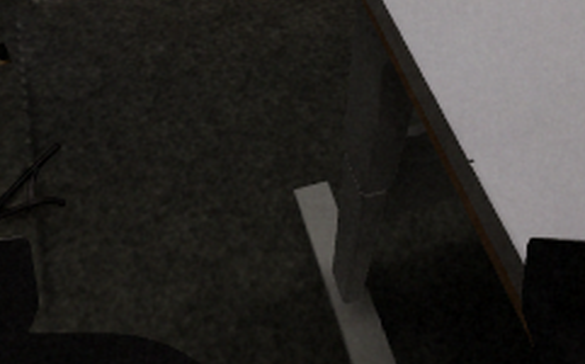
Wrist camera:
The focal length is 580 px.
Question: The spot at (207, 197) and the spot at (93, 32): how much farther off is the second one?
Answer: 190 mm

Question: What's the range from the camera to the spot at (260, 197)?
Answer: 975 mm

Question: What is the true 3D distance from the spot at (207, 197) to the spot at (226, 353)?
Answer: 259 mm

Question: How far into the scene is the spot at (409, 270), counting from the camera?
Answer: 905 mm

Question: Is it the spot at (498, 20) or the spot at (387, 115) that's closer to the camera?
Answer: the spot at (498, 20)

